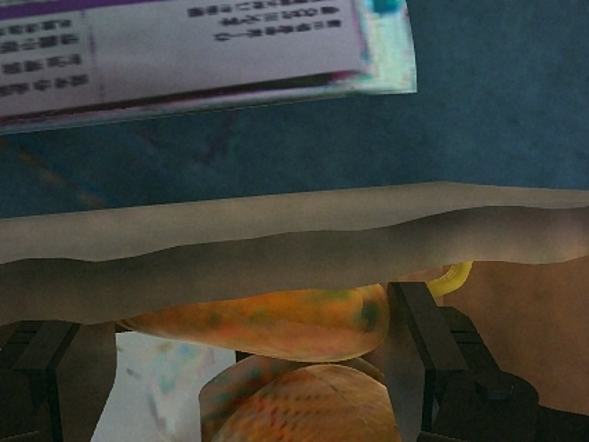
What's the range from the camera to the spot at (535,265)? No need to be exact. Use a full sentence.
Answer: The picture puts the spot at (535,265) at a depth of 7 in.
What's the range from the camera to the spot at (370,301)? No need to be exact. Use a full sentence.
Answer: The picture puts the spot at (370,301) at a depth of 5 in.
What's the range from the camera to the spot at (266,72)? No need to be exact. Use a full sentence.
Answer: The picture puts the spot at (266,72) at a depth of 8 in.
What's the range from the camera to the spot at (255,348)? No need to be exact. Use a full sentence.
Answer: The picture puts the spot at (255,348) at a depth of 5 in.
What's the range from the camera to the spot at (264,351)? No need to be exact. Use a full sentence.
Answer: The picture puts the spot at (264,351) at a depth of 5 in.
